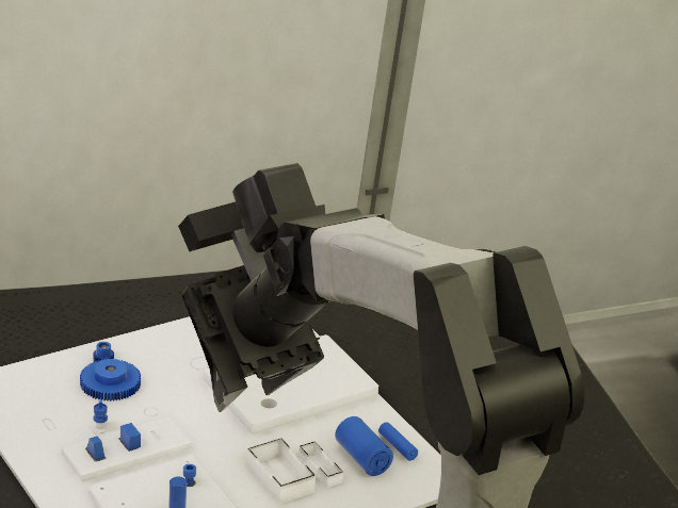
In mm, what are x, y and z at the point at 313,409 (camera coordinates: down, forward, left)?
(158, 1742, 25)

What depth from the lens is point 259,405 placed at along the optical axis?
1.734m

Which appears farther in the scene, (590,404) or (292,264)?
(590,404)

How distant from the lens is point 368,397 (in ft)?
5.829

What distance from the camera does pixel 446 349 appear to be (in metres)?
1.130

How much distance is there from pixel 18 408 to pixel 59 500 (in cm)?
15.1

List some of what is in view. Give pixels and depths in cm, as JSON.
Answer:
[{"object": "large blue cylinder", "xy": [353, 436], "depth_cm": 167.6}, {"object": "blue peg", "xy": [175, 498], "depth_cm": 156.6}, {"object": "thin blue cylinder", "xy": [394, 438], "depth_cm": 170.4}]

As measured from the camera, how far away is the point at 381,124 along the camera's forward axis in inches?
110.80

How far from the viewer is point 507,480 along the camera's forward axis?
1.173 m

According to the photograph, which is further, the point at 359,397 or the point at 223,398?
the point at 359,397

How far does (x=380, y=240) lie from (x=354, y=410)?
1.734 feet

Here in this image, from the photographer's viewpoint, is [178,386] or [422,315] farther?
[178,386]

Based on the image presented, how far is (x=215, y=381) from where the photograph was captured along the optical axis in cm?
153.7

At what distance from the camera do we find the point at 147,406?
1741 mm

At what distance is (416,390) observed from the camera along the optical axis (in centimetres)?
180.9

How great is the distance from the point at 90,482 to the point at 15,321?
29.8cm

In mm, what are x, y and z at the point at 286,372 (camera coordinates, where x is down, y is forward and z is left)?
(104, 1504, 46)

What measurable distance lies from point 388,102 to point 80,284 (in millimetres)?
977
